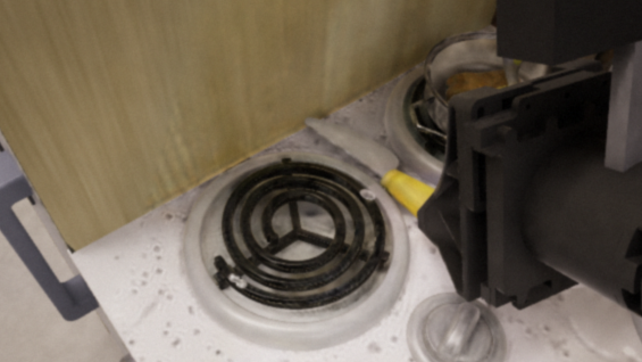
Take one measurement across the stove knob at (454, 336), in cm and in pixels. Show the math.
True span ≈ 3.7 cm
Edges: (422, 336), (492, 336)
Span in the image = 492 - 422 = 70 px
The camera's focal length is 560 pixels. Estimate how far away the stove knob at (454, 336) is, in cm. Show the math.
Depth = focal length * true span / span in the image = 560 * 3.7 / 70 = 29.6 cm
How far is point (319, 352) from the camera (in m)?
0.30
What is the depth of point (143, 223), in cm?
34.7
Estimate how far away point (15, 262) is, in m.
1.02
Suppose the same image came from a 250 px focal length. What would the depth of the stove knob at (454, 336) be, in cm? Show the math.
Depth = focal length * true span / span in the image = 250 * 3.7 / 70 = 13.2 cm
